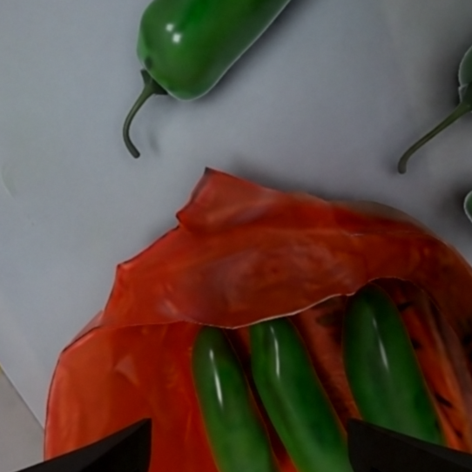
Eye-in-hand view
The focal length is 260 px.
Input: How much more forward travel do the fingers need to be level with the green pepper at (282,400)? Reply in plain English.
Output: Counting only the direction the gripper points, the green pepper at (282,400) is ahead of the jaw tips by 4.3 cm.
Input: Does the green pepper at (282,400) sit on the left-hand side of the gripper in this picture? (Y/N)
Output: N
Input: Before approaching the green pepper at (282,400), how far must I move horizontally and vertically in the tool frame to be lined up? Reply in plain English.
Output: To center the green pepper at (282,400) on the tool axis, the gripper moves 2.2 cm to the right and 1.0 cm down.
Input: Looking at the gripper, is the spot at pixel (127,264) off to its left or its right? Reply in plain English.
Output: To line up with the spot at pixel (127,264), the gripper must shift left.
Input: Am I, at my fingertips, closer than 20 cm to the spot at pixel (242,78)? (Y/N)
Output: Y
